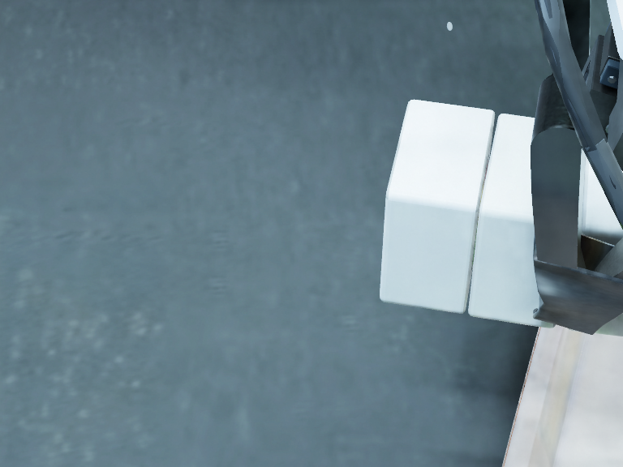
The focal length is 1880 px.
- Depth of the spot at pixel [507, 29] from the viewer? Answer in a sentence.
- It's roughly 643 mm from the lens.
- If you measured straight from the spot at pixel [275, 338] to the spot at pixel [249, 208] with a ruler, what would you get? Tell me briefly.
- Around 55 mm, point to point.
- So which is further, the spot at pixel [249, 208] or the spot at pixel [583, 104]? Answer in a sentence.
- The spot at pixel [249, 208] sits farther back.
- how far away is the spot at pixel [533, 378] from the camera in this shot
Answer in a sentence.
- It's 511 mm away.
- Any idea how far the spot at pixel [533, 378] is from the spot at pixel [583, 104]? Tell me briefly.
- Around 208 mm.
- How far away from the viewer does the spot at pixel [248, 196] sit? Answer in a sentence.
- Its depth is about 579 mm.
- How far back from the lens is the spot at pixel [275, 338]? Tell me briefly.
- Around 536 mm.
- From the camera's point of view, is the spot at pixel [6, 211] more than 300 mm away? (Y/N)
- Y
